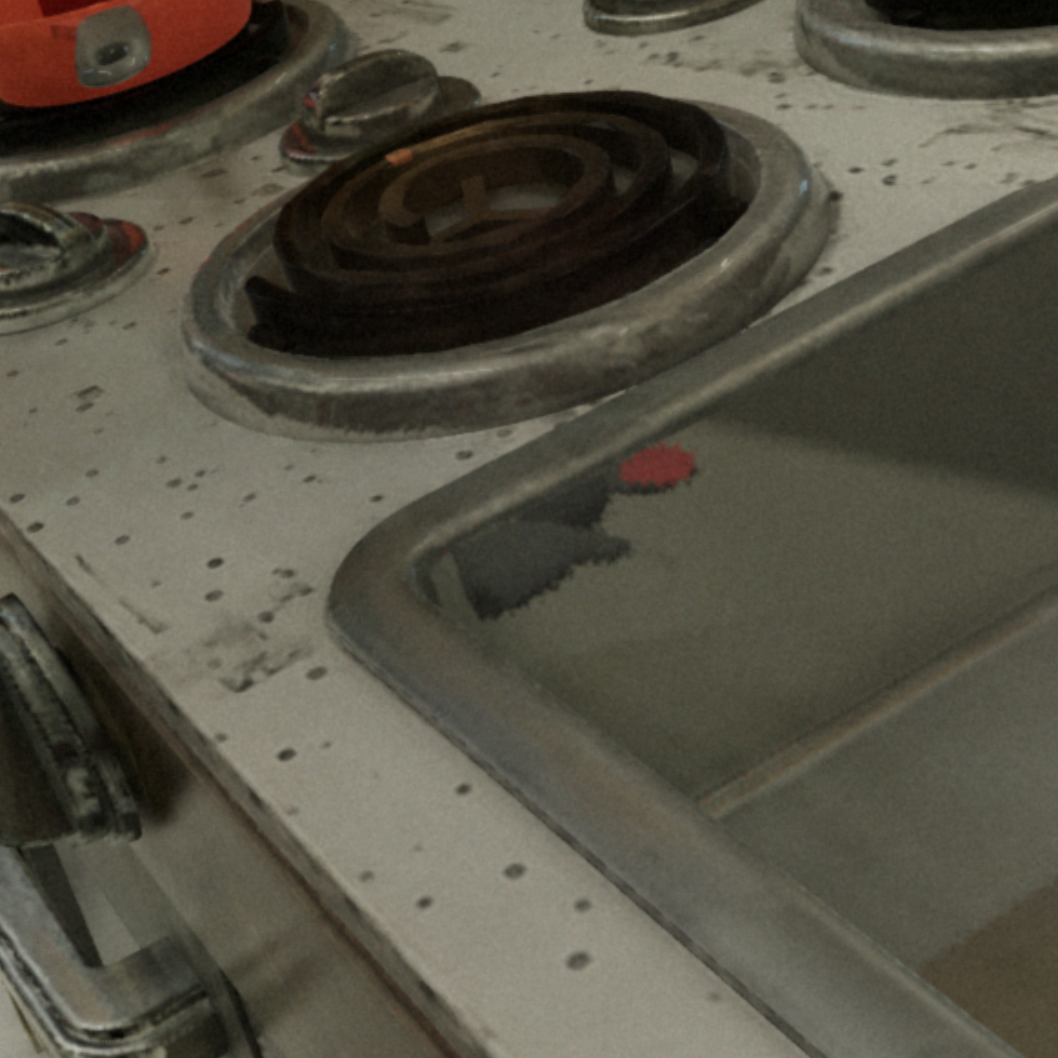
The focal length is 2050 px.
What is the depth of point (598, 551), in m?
0.342
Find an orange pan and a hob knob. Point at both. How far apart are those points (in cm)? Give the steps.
Orange pan: at (15, 48), depth ≈ 55.3 cm
Hob knob: at (368, 88), depth ≈ 51.3 cm
Offset across the image ≈ 9.4 cm
Depth offset = 55.3 - 51.3 = 4.0 cm
Distance = √(offset across the image² + depth offset²) = √(9.4² + 4.0²) = 10.2 cm
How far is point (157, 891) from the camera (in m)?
0.451
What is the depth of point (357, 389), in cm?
37.1
